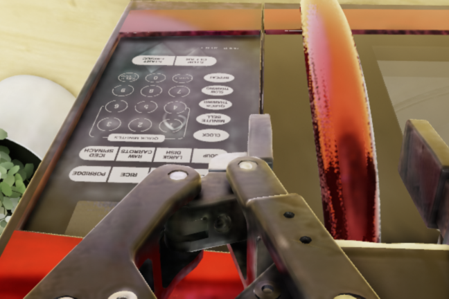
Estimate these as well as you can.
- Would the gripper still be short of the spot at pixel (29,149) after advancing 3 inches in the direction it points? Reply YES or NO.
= YES.
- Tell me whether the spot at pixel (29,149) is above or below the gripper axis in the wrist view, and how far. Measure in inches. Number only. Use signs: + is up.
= -3.5
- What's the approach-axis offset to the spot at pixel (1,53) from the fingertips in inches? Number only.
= 9.4
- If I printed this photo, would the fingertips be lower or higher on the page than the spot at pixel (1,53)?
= Lower.
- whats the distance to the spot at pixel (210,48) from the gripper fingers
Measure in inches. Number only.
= 5.8
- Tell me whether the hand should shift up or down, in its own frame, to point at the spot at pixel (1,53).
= down
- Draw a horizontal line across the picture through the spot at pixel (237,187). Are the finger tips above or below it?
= Above.
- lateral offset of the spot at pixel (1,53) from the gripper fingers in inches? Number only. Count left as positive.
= +10.1
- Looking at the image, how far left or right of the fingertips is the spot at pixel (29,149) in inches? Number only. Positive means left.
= +8.1
